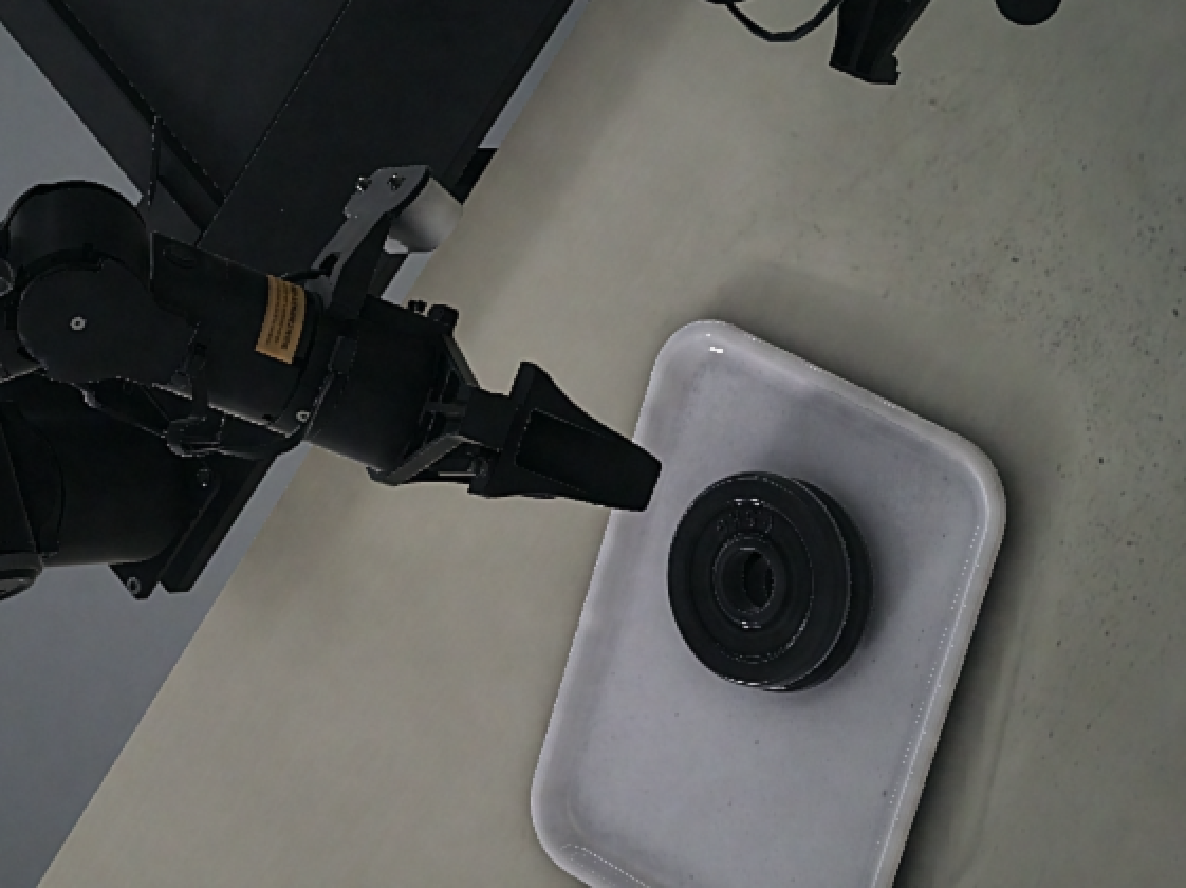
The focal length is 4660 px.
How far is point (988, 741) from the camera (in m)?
1.959
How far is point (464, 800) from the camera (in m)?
2.160
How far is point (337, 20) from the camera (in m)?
2.187
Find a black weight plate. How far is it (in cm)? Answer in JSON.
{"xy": [817, 614], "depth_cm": 197.7}
